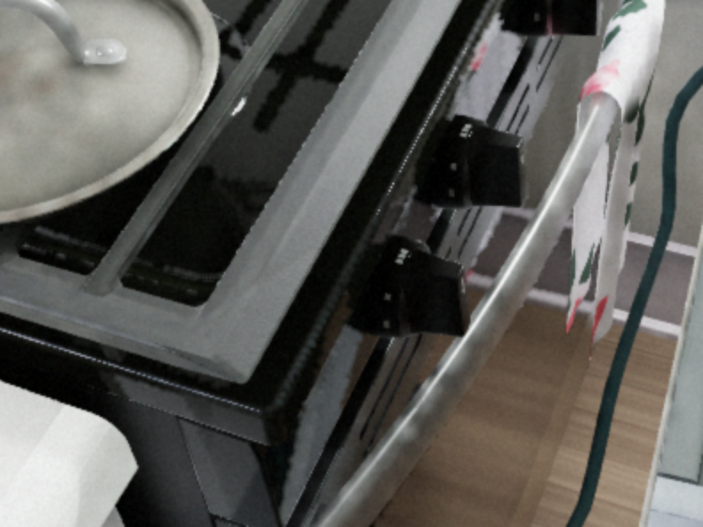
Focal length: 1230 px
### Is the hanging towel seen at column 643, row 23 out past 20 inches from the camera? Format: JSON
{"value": true}

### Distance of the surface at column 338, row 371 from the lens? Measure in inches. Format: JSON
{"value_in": 23.2}

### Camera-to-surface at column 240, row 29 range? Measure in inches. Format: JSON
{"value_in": 27.7}

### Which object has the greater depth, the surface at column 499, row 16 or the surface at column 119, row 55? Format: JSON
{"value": "surface at column 499, row 16"}

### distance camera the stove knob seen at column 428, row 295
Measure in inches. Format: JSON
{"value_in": 23.7}

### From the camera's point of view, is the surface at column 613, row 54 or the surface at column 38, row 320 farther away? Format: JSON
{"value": "surface at column 613, row 54"}

